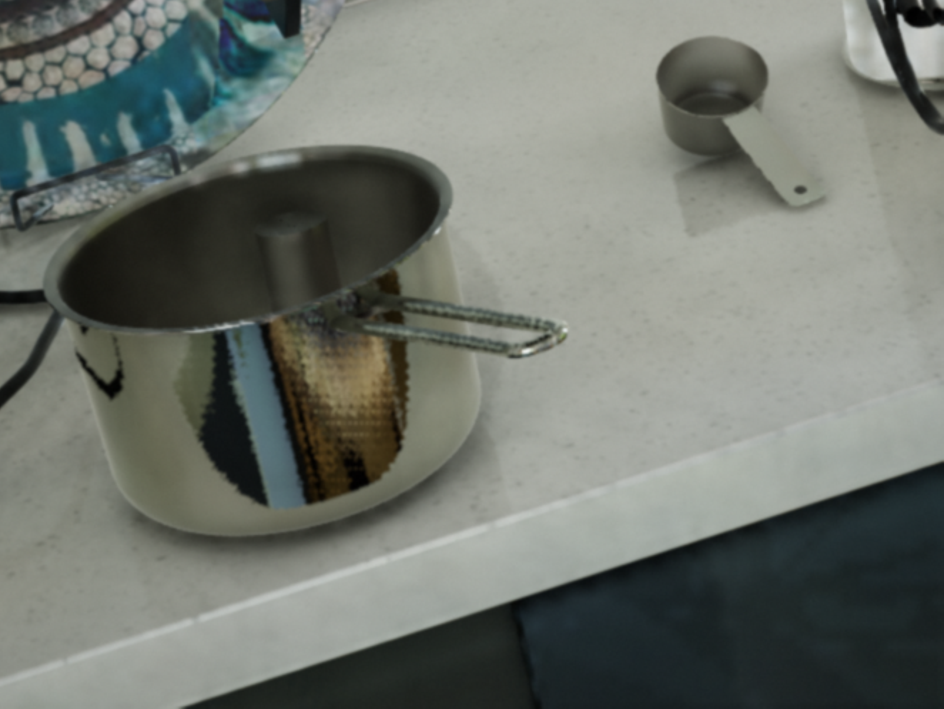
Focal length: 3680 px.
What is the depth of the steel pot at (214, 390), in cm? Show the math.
Actual size ≈ 15.9 cm
Edge pixels: (92, 410), (457, 272)
Size in the image = √((457 - 92)² + (410 - 272)²) = 390 px
Distance = focal length × actual size / size in the image = 3680 × 15.9 / 390 = 150.0 cm
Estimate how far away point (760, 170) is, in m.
1.695
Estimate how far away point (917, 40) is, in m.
1.744
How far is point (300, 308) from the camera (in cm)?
143.5
